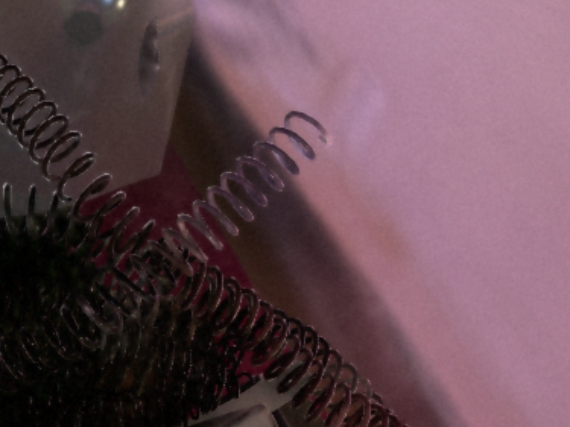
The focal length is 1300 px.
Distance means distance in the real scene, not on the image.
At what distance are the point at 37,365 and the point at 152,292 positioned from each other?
3.8 cm

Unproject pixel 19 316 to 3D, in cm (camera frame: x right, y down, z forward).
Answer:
(-7.9, 3.1, 38.0)

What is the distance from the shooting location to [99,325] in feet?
1.167

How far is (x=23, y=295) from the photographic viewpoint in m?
0.386

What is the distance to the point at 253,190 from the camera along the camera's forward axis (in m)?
0.363

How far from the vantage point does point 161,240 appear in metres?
0.380

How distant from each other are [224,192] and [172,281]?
2.9cm

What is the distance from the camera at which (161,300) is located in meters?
0.401

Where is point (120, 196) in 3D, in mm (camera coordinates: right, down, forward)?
(-47, -5, 373)

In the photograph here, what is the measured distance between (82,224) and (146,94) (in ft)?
0.172

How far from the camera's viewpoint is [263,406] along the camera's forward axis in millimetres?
349

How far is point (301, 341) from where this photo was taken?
0.398m

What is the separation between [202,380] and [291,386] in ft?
0.087

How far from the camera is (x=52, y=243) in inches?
14.97
